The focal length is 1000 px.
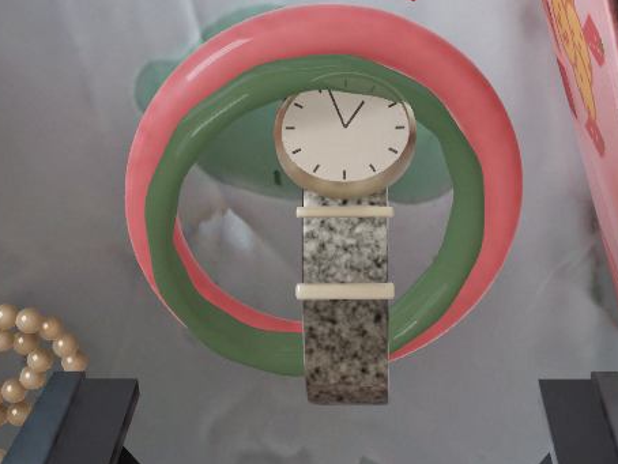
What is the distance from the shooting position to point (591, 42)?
7.25 inches

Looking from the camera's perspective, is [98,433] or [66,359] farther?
[66,359]

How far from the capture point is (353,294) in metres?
0.18

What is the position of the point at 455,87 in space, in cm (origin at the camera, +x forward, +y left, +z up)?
(20.0, -3.0, 2.9)

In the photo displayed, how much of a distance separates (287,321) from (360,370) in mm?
45

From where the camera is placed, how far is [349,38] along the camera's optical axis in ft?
0.64

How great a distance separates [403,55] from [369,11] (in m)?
0.01

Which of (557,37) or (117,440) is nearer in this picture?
(117,440)

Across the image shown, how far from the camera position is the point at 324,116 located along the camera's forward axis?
19.0cm

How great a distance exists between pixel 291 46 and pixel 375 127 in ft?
0.08

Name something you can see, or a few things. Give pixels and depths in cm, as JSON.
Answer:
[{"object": "green bangle", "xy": [249, 83], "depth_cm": 18.6}, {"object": "wristwatch", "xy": [349, 153], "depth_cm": 18.6}]

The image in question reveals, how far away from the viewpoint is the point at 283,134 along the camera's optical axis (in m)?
0.19

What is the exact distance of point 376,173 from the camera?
0.18 metres

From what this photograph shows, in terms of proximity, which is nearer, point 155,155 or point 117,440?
point 117,440

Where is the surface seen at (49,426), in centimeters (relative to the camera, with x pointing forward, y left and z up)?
(13.2, 3.3, -2.5)

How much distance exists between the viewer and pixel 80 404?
13.7cm

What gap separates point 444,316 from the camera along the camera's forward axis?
0.735ft

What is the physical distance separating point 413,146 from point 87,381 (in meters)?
0.08
